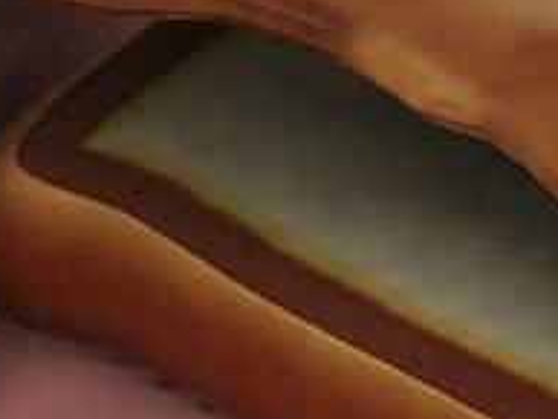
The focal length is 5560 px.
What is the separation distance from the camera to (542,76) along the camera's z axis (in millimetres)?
431

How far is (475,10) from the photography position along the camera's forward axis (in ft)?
1.421

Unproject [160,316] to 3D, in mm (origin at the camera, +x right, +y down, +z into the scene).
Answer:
(-10, 9, 460)

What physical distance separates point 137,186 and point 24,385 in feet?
0.065

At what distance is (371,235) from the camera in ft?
1.499

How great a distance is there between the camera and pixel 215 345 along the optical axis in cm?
45.7

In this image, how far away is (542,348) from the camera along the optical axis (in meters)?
0.448

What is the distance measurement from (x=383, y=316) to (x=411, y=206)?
0.012 m

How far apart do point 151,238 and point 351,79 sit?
2.4 centimetres

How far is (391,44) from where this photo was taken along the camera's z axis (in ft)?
1.415

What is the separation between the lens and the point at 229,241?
1.501ft

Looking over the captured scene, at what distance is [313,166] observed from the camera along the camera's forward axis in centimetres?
46.3

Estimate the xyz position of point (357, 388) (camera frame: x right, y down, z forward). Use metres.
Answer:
(0.006, 0.014, 0.449)

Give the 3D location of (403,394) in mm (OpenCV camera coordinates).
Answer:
(10, 15, 447)

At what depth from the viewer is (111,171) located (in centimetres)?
46.3
